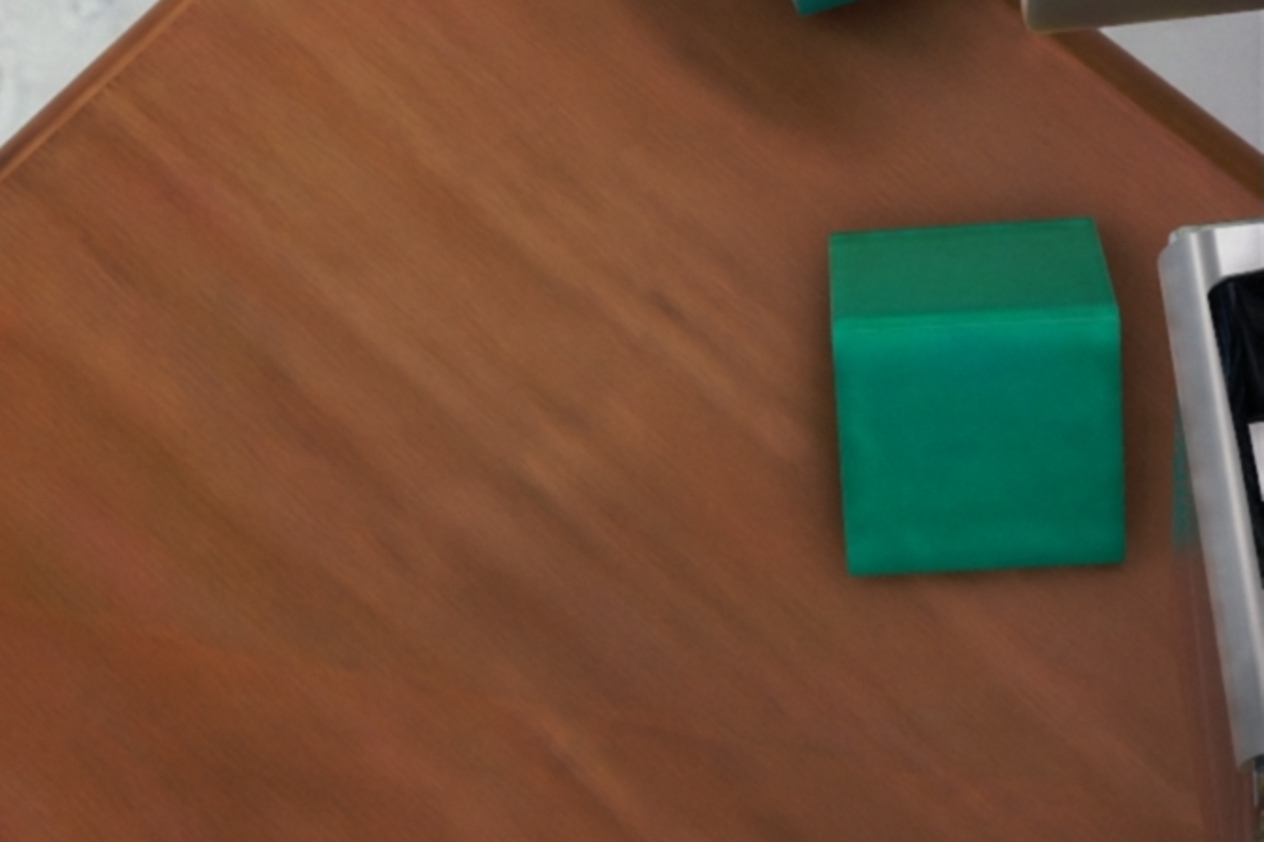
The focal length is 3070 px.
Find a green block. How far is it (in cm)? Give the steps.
Location: (1016, 477)
Edge pixels: (969, 224), (989, 568)
Apparent size = sqrt((989 - 969)**2 + (568 - 224)**2) = 345 px
True size ~ 3.9 cm
Depth = focal length * true size / apparent size = 3070 * 3.9 / 345 = 34.7 cm
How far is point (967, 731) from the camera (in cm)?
31.8
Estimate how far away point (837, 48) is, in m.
0.351
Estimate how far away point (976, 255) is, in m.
0.330
